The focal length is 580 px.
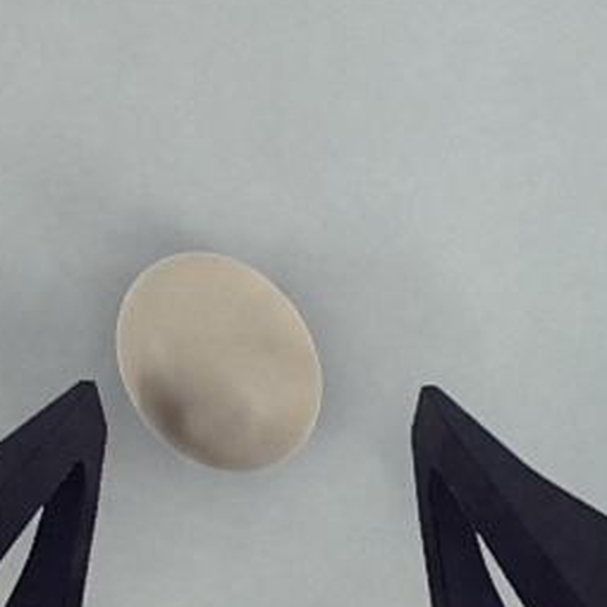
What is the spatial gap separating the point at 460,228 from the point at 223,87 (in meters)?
0.076

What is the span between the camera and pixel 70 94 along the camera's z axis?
0.147 m

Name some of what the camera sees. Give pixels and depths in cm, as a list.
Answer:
- brown egg (197, 393): 10.4 cm

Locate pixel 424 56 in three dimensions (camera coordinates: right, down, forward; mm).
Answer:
(36, -71, 154)

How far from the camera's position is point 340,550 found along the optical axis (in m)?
0.143

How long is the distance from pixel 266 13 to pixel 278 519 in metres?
0.140

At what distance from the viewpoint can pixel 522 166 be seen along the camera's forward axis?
0.501 feet

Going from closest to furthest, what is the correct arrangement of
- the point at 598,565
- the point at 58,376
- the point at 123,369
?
the point at 598,565
the point at 123,369
the point at 58,376

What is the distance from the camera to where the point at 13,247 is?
0.471 ft

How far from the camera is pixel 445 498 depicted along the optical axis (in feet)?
0.308

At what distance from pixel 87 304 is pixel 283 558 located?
0.083m

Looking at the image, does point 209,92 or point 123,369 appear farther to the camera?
point 209,92

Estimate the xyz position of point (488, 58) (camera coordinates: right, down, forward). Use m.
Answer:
(0.056, -0.072, 0.155)

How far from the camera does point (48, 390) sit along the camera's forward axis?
141 millimetres

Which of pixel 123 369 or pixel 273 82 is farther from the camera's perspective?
pixel 273 82

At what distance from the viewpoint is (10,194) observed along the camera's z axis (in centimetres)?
14.4

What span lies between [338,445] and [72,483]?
7.2 cm

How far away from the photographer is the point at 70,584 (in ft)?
0.274
